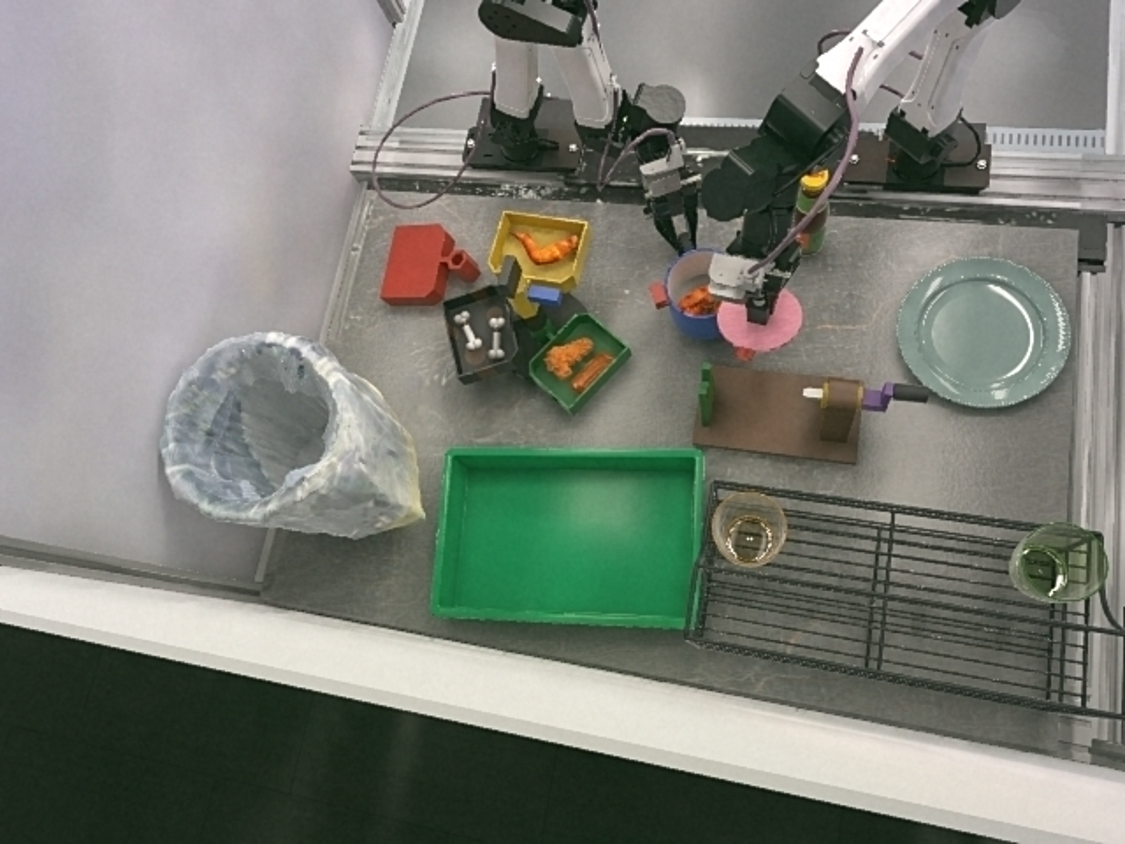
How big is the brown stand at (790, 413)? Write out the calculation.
Physical span ≈ 23.3 cm
Opposite edges: (697, 403), (861, 422)
Apparent span = √((861 - 697)² + (422 - 403)²) = 165 px
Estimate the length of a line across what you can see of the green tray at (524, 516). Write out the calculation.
Physical span ≈ 23.9 cm
Opposite edges: (563, 622), (572, 448)
Apparent span = √((572 - 563)² + (622 - 448)²) = 174 px
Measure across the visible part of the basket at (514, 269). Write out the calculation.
Physical span ≈ 15.3 cm
Opposite edges: (521, 316), (548, 216)
Apparent span = √((548 - 521)² + (316 - 216)²) = 104 px
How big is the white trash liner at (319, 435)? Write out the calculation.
Physical span ≈ 32.6 cm
Opposite edges: (165, 416), (414, 447)
Apparent span = √((414 - 165)² + (447 - 416)²) = 251 px
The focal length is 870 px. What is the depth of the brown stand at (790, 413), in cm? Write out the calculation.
Distance from the camera = focal length × physical span / apparent span = 870 × 23.3 / 165 = 122.9 cm
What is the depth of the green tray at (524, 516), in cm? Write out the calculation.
Distance from the camera = focal length × physical span / apparent span = 870 × 23.9 / 174 = 119.5 cm
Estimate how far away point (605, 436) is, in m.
1.289
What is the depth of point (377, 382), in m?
1.394
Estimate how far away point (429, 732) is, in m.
1.978
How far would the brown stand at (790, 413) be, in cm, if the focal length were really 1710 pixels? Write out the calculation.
Distance from the camera = focal length × physical span / apparent span = 1710 × 23.3 / 165 = 241.5 cm
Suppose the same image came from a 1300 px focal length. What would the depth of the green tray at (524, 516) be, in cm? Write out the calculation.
Distance from the camera = focal length × physical span / apparent span = 1300 × 23.9 / 174 = 178.6 cm
